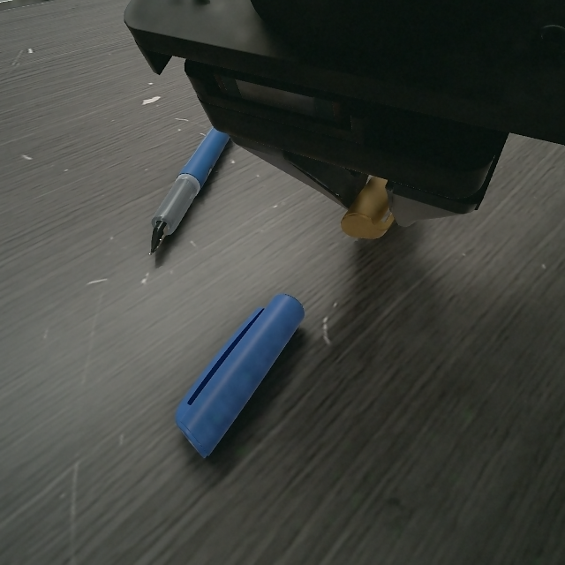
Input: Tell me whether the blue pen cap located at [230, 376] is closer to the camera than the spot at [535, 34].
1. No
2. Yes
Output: 1.
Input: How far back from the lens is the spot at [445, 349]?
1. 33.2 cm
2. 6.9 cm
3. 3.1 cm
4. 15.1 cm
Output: 4.
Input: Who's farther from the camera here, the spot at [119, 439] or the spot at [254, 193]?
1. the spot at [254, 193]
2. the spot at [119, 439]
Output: 1.
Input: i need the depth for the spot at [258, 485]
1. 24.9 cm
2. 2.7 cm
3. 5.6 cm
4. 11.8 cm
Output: 4.
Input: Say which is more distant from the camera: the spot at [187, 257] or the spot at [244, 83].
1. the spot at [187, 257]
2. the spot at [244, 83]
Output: 1.
